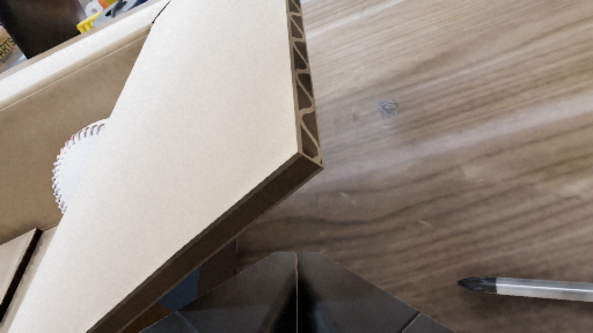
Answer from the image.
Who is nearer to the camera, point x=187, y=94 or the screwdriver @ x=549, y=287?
Of the screwdriver @ x=549, y=287 and point x=187, y=94, the one nearer the lens is point x=187, y=94.
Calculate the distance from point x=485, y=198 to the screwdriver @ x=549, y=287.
Point x=485, y=198 and the screwdriver @ x=549, y=287 sit about 53 millimetres from each other.
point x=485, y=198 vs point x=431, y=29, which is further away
Depth comparison of point x=485, y=198 and point x=431, y=29: the farther is point x=431, y=29.
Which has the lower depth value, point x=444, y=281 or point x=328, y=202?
Checking point x=444, y=281 against point x=328, y=202, the one with less depth is point x=444, y=281.
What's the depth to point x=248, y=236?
From the lens, point x=248, y=236 is about 232 millimetres away.
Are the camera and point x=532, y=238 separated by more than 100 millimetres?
Yes.
